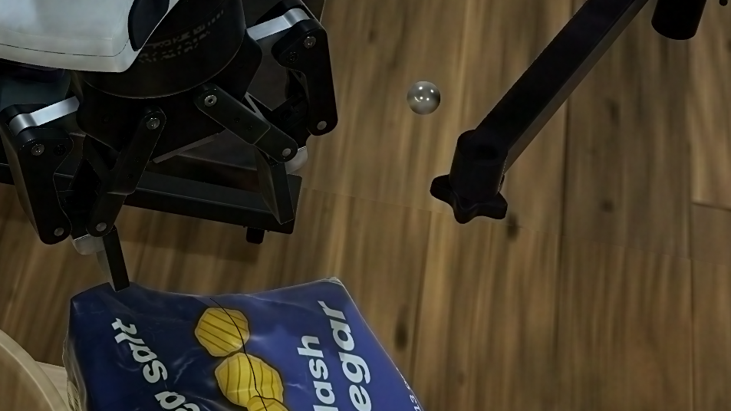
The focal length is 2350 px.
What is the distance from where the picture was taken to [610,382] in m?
2.505

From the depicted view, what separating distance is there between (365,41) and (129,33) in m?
2.011

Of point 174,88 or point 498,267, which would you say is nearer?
point 174,88

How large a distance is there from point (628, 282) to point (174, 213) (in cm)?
51.8

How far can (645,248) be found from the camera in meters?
2.673

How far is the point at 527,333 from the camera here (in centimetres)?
254.0

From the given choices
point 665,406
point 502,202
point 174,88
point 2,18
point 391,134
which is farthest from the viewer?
point 391,134

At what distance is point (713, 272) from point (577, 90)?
1.078 feet

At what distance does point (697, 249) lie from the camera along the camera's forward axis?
2686 millimetres

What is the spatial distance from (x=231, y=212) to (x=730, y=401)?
0.570m

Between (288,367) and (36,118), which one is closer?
(36,118)

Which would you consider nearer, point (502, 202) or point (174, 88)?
point (174, 88)

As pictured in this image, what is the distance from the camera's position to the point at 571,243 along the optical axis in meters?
2.658

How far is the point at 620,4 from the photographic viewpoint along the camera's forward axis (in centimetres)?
132.3

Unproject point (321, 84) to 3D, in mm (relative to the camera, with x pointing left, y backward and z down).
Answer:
(19, -1011, -52)

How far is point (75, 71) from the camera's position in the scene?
957 millimetres

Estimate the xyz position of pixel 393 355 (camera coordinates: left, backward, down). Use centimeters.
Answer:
(-2.9, -248.2, 15.8)

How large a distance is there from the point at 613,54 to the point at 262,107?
1.934m

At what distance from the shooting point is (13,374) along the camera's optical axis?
1155 mm

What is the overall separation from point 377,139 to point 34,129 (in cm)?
178.2

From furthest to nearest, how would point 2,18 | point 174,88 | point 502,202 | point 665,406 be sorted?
point 665,406 → point 502,202 → point 174,88 → point 2,18

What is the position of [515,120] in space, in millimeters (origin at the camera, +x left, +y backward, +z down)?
(-79, -1235, -45)

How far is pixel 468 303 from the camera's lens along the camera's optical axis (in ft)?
8.396
